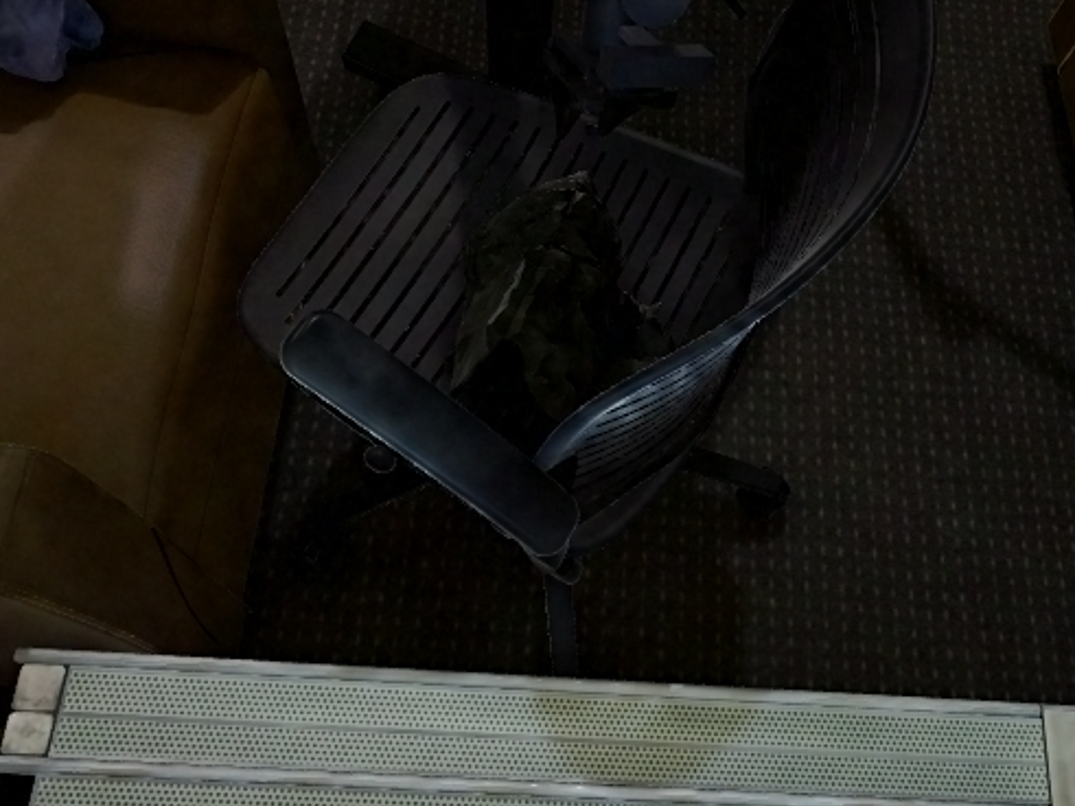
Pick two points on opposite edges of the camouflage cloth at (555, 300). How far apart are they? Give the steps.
Physical size ≈ 20.0 cm
Edges: (455, 356), (620, 265)
Size in pixels = √((620 - 455)² + (356 - 265)²) = 188 px
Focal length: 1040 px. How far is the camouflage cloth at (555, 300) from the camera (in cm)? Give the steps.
Depth = focal length × physical size / size in pixels = 1040 × 20.0 / 188 = 110.6 cm
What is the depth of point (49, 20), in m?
1.025
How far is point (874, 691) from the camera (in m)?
1.412
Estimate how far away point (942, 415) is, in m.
1.584
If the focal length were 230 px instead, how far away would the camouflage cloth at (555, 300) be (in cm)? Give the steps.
Depth = focal length × physical size / size in pixels = 230 × 20.0 / 188 = 24.5 cm
